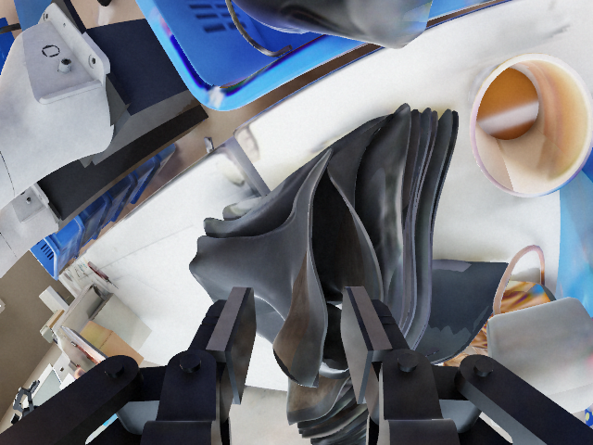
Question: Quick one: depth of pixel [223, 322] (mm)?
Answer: Pixel [223, 322] sits about 77 mm away.

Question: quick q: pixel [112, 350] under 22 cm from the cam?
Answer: no

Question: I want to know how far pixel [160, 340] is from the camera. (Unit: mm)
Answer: 744 mm.

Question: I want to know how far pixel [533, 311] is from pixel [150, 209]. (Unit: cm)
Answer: Approximately 41.6 cm.

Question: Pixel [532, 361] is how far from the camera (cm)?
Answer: The depth is 9.6 cm.

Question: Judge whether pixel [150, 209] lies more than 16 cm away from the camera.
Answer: yes

